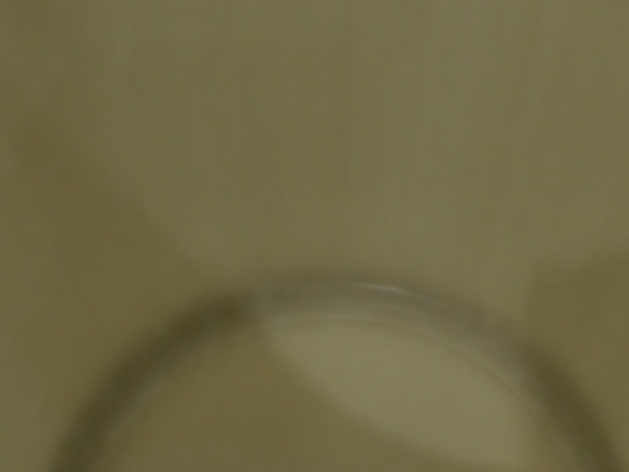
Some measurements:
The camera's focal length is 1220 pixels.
The estimated depth of the spot at <201, 318> from the camera is 5.8 in.
The estimated depth of the spot at <16, 45> from the camera is 4.0 in.
The estimated depth of the spot at <518, 100> from the camera is 4.6 in.
The estimated depth of the spot at <353, 2> from the camera is 4.5 in.
The estimated depth of the spot at <437, 6> from the camera is 4.4 in.
